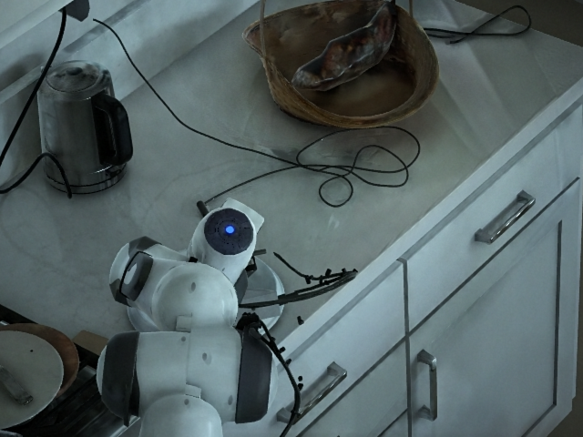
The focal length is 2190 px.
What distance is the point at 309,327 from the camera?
3348 millimetres

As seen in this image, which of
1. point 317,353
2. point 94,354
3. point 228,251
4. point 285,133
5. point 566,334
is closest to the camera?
point 228,251

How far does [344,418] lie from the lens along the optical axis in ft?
11.749

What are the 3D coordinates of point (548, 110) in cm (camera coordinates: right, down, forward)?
(44.0, -18.4, 374.0)

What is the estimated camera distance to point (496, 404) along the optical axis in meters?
4.055

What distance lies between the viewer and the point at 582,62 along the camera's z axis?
3.836 m

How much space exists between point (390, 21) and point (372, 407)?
681 mm

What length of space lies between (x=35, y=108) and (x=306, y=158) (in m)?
0.460

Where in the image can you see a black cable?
[202,208]

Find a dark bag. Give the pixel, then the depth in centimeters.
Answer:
[312,76], 373.3 centimeters

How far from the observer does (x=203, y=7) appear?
391.9 cm

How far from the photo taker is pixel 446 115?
3734mm

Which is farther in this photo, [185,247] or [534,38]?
[534,38]

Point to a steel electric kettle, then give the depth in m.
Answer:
(84, 131), 3.541 m

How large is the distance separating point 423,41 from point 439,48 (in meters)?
0.150

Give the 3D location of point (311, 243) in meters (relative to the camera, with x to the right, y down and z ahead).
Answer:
(0.033, 0.040, 3.479)

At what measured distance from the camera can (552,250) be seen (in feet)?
13.160

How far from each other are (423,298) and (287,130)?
369 mm

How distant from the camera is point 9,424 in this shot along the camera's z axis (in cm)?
309.4

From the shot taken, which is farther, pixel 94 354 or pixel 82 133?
pixel 82 133
